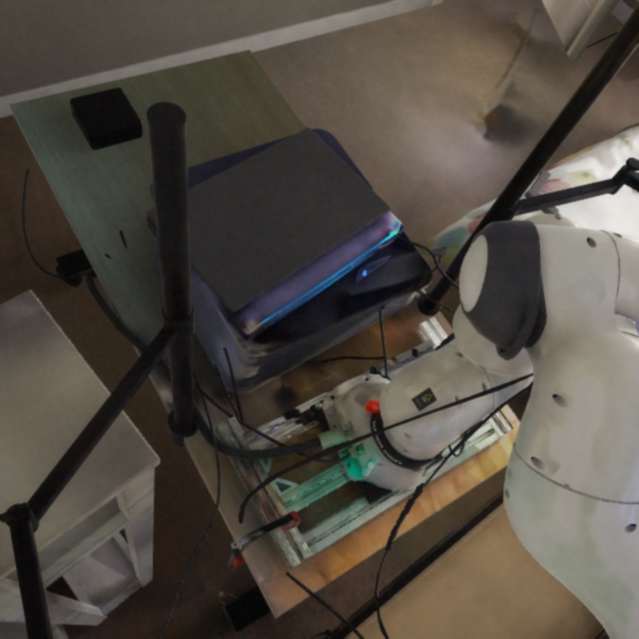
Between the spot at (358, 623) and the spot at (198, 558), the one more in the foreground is the spot at (358, 623).
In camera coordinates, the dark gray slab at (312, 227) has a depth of 3.5 feet.
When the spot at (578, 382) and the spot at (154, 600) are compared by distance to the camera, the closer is the spot at (578, 382).
